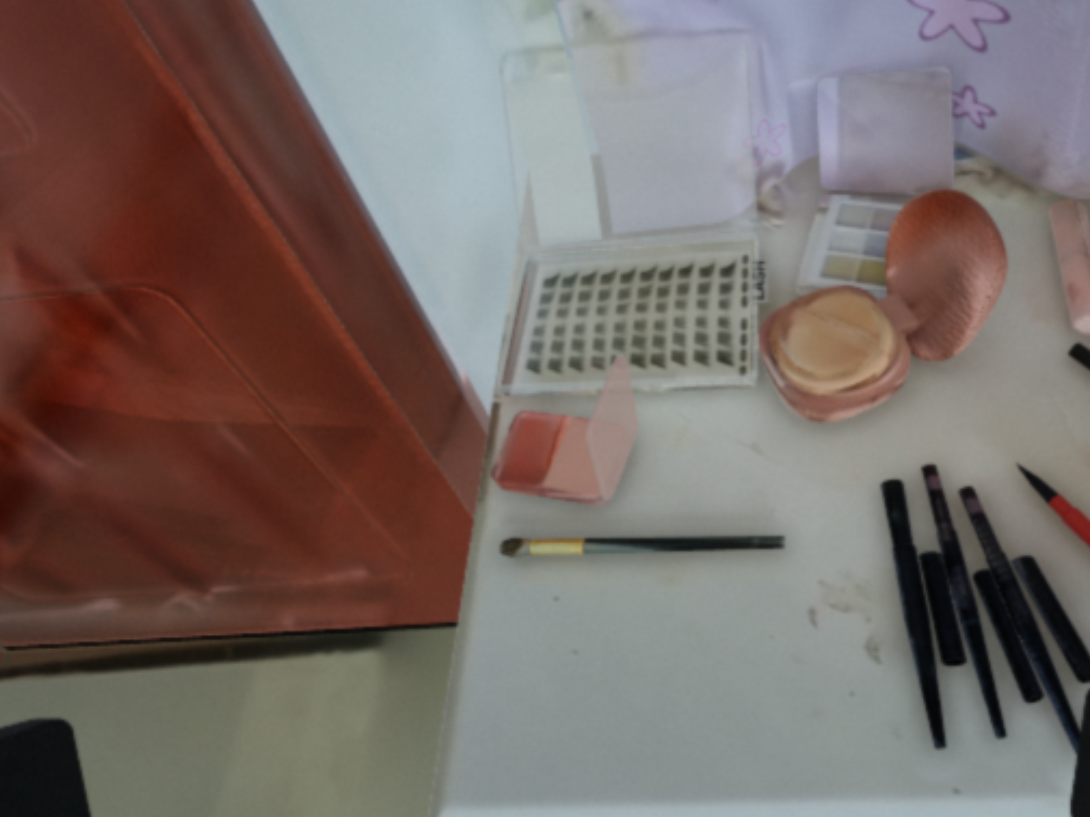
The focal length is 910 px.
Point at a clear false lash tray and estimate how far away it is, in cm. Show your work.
Pixel: (572, 145)
Edge pixels: (517, 220), (756, 211)
Apparent size = √((756 − 517)² + (220 − 211)²) = 239 px
Physical size ≈ 13.8 cm
Distance from the camera = focal length × physical size / apparent size = 910 × 13.8 / 239 = 52.5 cm
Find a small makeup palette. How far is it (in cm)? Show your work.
Pixel: (913, 109)
Edge pixels: (817, 136), (953, 129)
Apparent size = √((953 − 817)² + (136 − 129)²) = 136 px
Physical size ≈ 7.2 cm
Distance from the camera = focal length × physical size / apparent size = 910 × 7.2 / 136 = 48.2 cm
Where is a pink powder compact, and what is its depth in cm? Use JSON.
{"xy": [937, 256], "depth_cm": 43.9}
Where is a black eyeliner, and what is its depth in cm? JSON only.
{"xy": [993, 558], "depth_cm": 38.5}
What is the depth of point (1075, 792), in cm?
8.2
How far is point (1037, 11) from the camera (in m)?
0.426
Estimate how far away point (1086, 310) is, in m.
0.444
